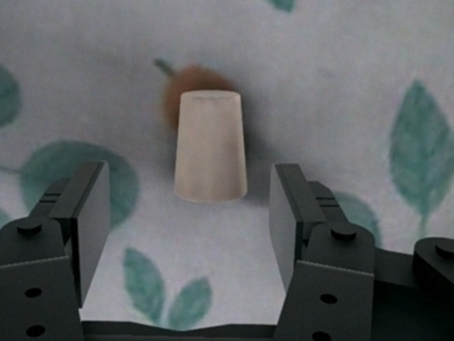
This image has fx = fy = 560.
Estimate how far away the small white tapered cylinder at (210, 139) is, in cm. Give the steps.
Real size ≈ 3.0 cm
Endpoints: (210, 90), (210, 202)
Size in pixels = 202 − 90 = 112 px
Distance from the camera = focal length × real size / size in pixels = 560 × 3.0 / 112 = 15.0 cm
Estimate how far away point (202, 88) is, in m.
0.160
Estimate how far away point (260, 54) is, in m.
0.157
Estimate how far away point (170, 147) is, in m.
0.165
